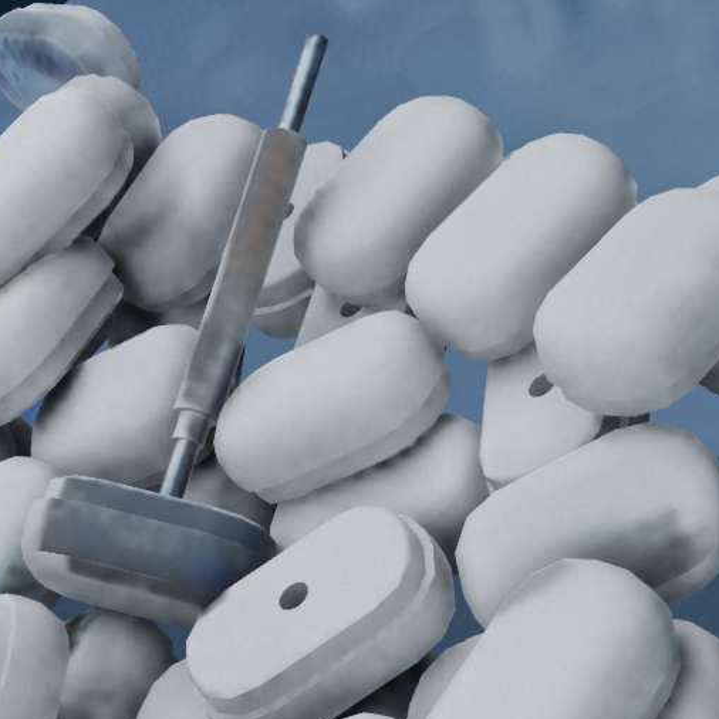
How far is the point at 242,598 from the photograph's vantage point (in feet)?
0.98

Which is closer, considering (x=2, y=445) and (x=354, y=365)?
(x=354, y=365)

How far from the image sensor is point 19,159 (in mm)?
357

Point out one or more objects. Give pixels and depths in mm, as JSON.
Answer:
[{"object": "white rounded block", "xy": [323, 598], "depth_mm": 293}]

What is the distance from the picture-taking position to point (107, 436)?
0.34 m

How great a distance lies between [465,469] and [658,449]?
0.03 m

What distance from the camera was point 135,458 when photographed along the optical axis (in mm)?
341

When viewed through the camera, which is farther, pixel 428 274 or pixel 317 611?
pixel 428 274

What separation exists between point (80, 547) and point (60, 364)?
4.1 centimetres

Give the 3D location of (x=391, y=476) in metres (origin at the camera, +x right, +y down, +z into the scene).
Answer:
(0.004, 0.015, 0.320)

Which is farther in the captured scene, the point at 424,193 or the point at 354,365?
the point at 424,193

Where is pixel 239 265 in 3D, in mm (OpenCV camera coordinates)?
(-16, -12, 339)

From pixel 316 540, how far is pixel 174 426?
44mm

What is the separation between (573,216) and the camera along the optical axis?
31.9 centimetres

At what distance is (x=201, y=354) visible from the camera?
335 millimetres

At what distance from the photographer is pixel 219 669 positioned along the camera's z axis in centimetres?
29.4

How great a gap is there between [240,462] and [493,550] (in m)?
0.05

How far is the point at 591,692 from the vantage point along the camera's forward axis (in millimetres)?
262
